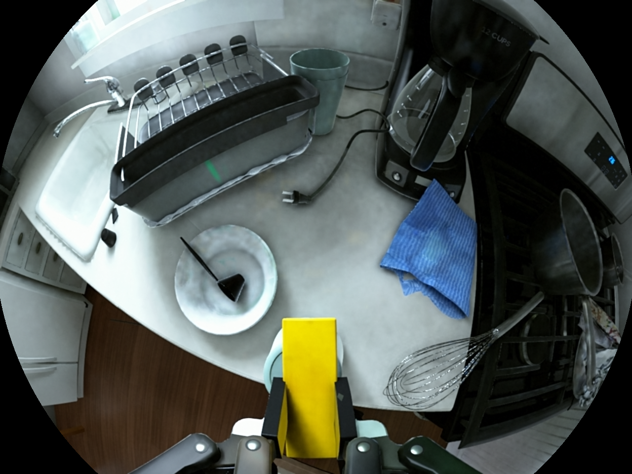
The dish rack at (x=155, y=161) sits 23.5 cm from the camera.
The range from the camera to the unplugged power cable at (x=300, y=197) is 31.2 cm.
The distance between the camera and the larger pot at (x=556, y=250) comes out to 19.4 cm.
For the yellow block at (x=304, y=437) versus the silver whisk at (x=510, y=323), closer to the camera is the yellow block.
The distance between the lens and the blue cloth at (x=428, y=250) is 30.0 cm.
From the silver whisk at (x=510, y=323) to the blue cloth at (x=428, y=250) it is 17.2 cm.
